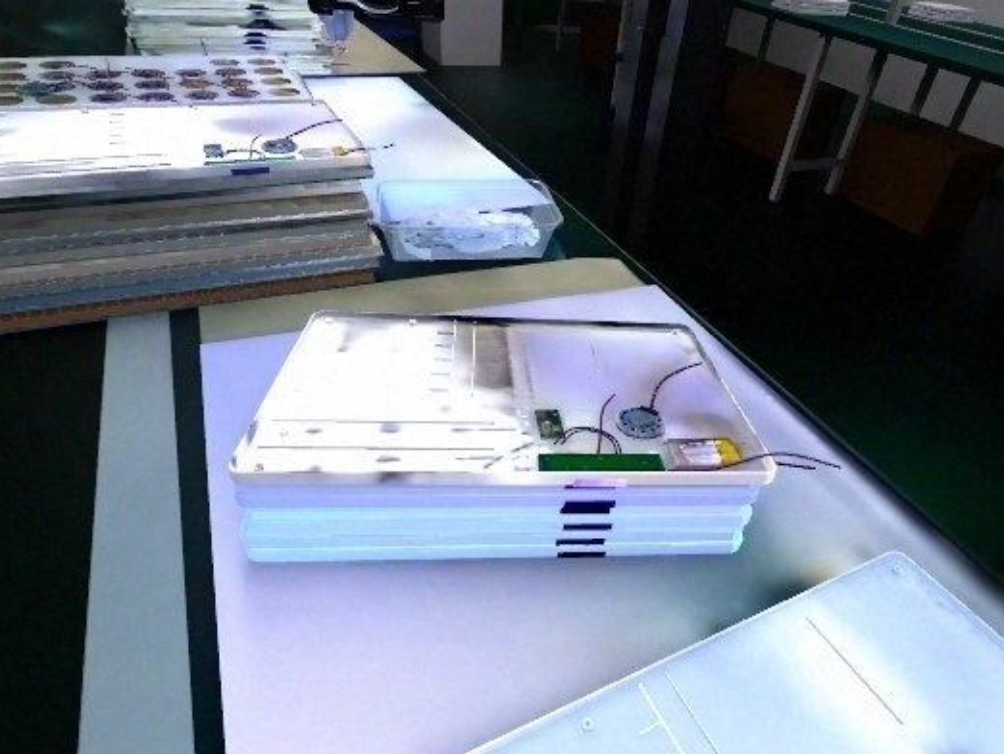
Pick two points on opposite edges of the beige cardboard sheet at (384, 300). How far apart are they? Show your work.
Actual size: about 39.5 cm
Endpoints: (200, 325), (628, 269)
Apparent size = sqrt((628 - 200)^2 + (325 - 269)^2) = 432 px
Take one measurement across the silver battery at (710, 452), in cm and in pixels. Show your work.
Actual size: about 4.0 cm
Endpoints: (667, 452), (736, 452)
Apparent size = 736 - 667 = 69 px
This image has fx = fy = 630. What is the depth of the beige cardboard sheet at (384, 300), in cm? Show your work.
Distance from the camera = focal length * actual size / apparent size = 630 * 39.5 / 432 = 57.6 cm
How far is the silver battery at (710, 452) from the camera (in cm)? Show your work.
Distance from the camera = focal length * actual size / apparent size = 630 * 4.0 / 69 = 36.5 cm
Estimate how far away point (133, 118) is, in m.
0.571
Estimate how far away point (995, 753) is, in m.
0.274
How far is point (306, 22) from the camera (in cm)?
106.0
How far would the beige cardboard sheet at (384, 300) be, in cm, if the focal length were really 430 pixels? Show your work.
Distance from the camera = focal length * actual size / apparent size = 430 * 39.5 / 432 = 39.3 cm
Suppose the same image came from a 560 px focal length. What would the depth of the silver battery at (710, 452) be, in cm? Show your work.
Distance from the camera = focal length * actual size / apparent size = 560 * 4.0 / 69 = 32.5 cm
